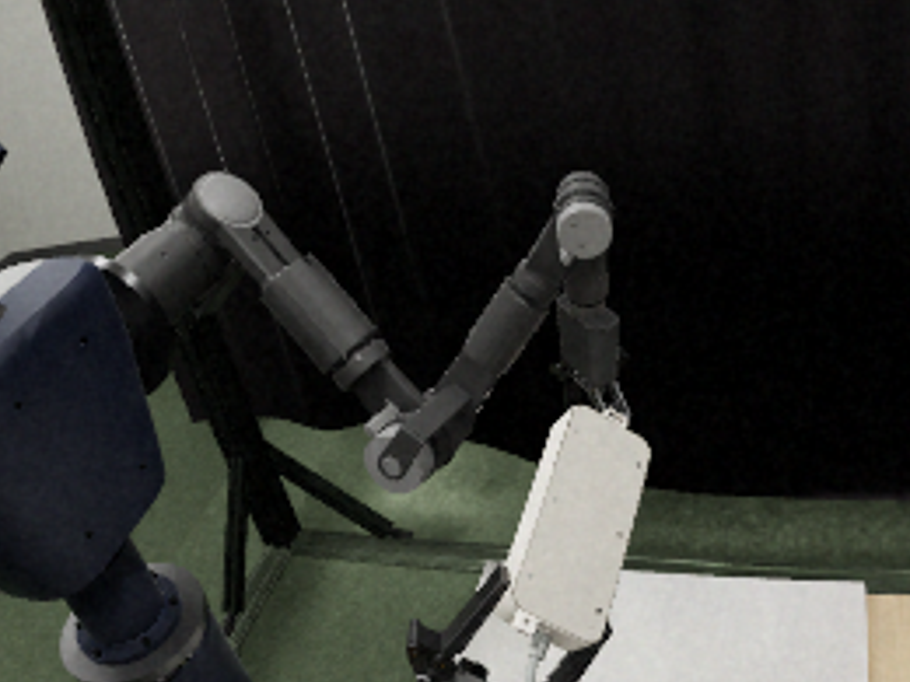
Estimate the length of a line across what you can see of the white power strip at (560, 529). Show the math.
Actual size ~ 7.4 cm
Edge pixels: (521, 519), (626, 548)
Apparent size = sqrt((626 - 521)**2 + (548 - 519)**2) = 109 px
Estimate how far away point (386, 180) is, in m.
1.999
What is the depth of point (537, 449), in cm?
224.4
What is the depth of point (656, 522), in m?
2.010
